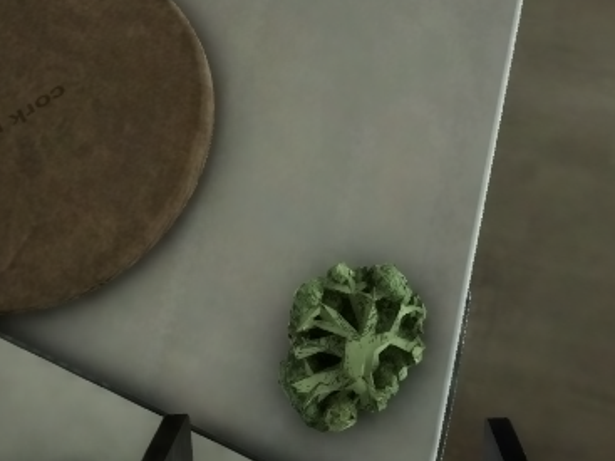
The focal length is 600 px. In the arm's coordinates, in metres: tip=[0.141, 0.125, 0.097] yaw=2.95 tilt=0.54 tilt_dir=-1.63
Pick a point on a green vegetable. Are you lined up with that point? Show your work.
Green vegetable: at (335, 327)
Going straight down, the gripper lands at: (351, 421)
Gap right in the picture ≈ -0.004 m
Gap up in the picture ≈ 0.033 m
Picture right, in the arm's axes = (cos(yaw), sin(yaw)) = (cos(2.95), sin(2.95)) = (-0.982, 0.190)
Picture up, in the arm's axes = (-sin(yaw), cos(yaw)) = (-0.190, -0.982)
Move = gap right × picture right + gap up × picture up = -0.004 × (-0.982, 0.190) + 0.033 × (-0.190, -0.982) = (-0.002, -0.033) m
Target = tip + move = (0.141, 0.125) + (-0.002, -0.033) = (0.139, 0.092) m
Distance to move = √((-0.002)² + (-0.033)²) = 0.033 m
Lined up (within 0.02 m)? 0.033 ≥ 0.02, so no
